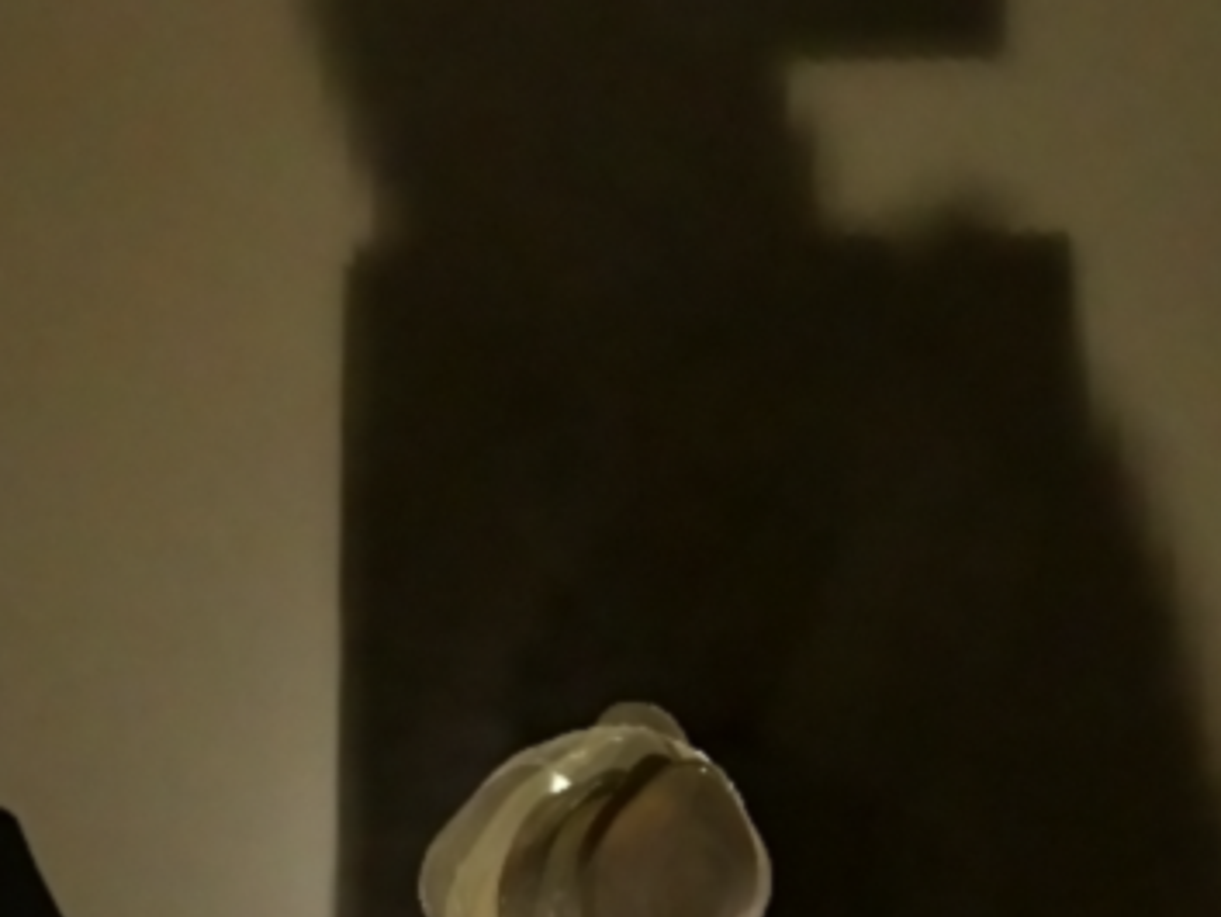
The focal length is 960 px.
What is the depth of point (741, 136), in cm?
16.2
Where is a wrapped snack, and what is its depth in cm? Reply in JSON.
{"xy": [541, 852], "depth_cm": 11.9}
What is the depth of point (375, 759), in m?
0.145
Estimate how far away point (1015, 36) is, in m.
0.169
